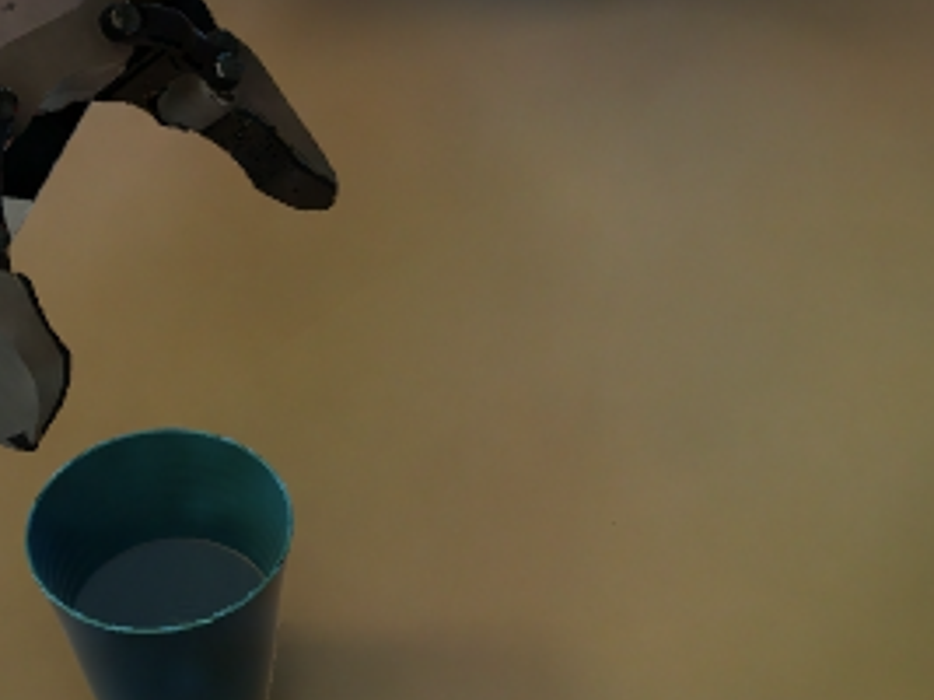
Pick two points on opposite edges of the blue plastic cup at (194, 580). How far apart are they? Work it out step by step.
Physical size ≈ 7.1 cm
Endpoints: (70, 641), (293, 533)
Apparent size = √((293 - 70)² + (641 - 533)²) = 248 px
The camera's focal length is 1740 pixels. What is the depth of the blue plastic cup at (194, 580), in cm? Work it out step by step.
Depth = focal length × physical size / apparent size = 1740 × 7.1 / 248 = 49.8 cm
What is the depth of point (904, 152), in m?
0.733
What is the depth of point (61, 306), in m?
0.697
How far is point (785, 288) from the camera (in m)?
0.680
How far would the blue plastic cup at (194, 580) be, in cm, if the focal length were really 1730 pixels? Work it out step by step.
Depth = focal length × physical size / apparent size = 1730 × 7.1 / 248 = 49.5 cm
